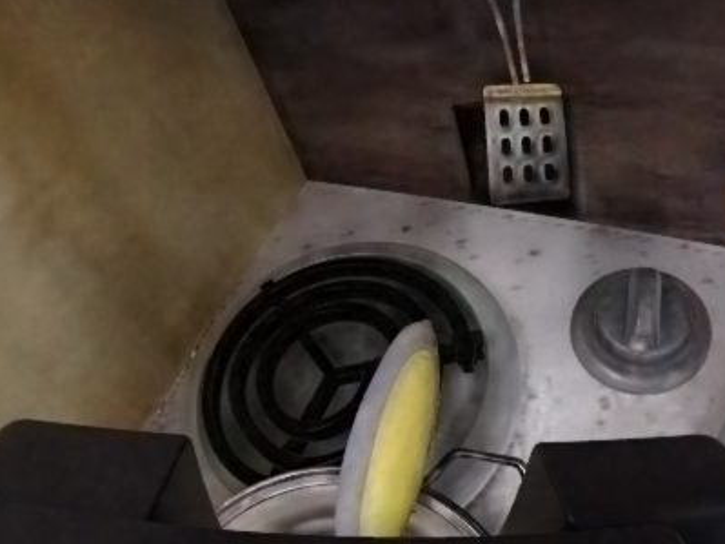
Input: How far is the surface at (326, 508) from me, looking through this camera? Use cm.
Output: 17.7 cm or so.
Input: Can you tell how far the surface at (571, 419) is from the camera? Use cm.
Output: 19.4 cm, roughly.
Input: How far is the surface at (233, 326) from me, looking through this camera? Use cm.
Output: Its depth is about 23.9 cm.
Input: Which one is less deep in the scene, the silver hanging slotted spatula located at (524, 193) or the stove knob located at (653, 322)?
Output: The stove knob, by the look of it.
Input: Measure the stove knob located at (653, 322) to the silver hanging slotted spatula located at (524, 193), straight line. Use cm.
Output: The distance is about 6.6 cm.
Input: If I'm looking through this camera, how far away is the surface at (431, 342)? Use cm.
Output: Around 16.7 cm.
